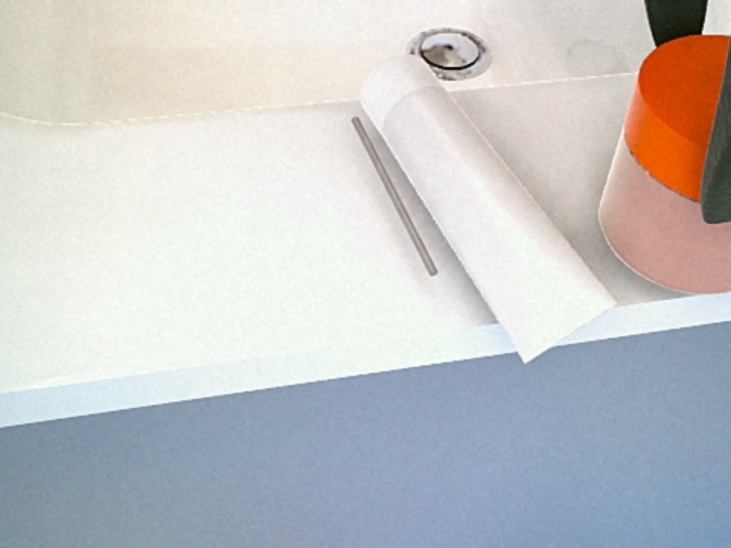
5 centimetres wide hole, the white tube at (545, 273) pass or not
yes
What is the depth value of the white tube at (545, 273)?
26.7 centimetres
So how far away from us is the sink drain stopper in this picture?
58.4 centimetres
